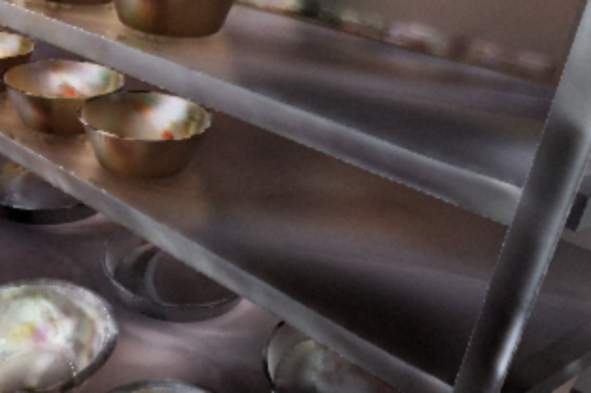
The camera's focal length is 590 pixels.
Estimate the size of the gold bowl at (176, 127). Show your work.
True size ≈ 11.8 cm
Edge pixels: (87, 135), (205, 135)
Size in the image = 205 − 87 = 118 px
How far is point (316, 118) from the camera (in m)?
0.416
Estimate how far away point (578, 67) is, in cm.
30.3
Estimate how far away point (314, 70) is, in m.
0.521
